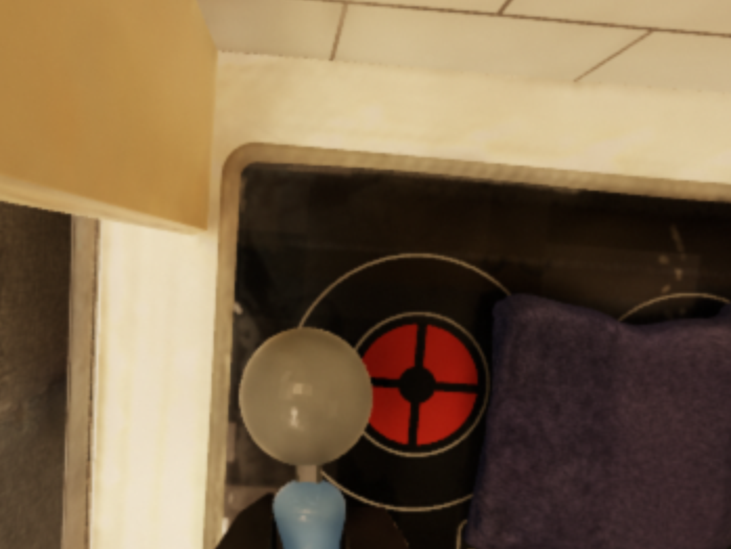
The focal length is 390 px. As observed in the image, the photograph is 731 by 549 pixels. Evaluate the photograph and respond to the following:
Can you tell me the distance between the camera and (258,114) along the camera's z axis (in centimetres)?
15.2

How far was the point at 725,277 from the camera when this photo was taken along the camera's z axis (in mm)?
177

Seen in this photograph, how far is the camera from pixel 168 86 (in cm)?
10.0

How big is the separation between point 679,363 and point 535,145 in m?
0.099

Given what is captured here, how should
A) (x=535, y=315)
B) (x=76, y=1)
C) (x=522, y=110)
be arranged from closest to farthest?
(x=76, y=1) → (x=535, y=315) → (x=522, y=110)

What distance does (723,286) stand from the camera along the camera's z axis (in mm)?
177

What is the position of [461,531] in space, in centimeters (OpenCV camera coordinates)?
(3.8, 10.7, 16.6)

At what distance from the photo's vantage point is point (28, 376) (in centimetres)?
27.2

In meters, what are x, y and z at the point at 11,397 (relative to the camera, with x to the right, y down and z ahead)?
(-0.267, 0.092, 0.258)

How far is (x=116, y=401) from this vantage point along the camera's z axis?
5.83 inches

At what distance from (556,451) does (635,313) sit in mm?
66

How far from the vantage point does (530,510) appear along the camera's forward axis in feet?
0.506

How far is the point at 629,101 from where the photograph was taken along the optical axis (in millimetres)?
173

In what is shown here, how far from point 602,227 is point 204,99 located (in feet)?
0.532

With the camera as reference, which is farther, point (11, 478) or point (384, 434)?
point (11, 478)

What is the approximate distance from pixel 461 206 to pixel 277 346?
0.099m
